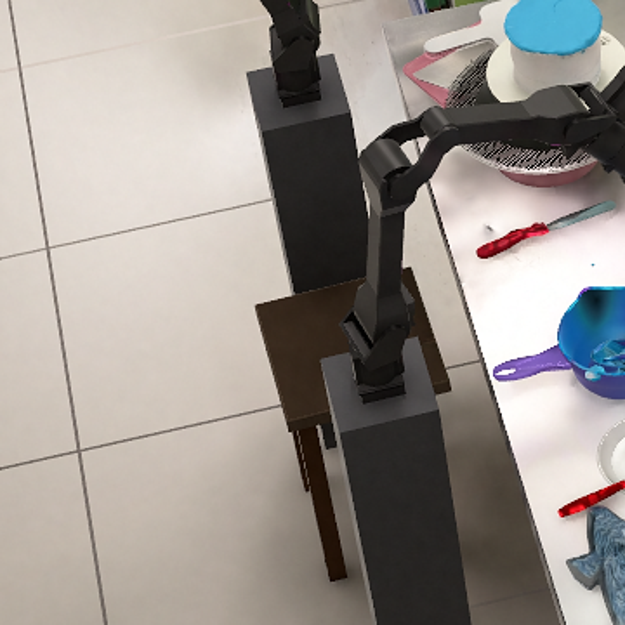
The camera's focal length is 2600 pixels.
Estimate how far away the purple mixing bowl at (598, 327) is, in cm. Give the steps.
Physical span: about 14.2 cm
Opposite edges: (580, 383), (595, 286)
Span in pixels = sqrt((595 - 580)^2 + (383 - 286)^2) = 98 px
Distance = focal length * physical span / span in pixels = 2600 * 14.2 / 98 = 376.7 cm
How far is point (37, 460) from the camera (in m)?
4.55
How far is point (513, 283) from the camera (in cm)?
370.6
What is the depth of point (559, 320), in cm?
365.3
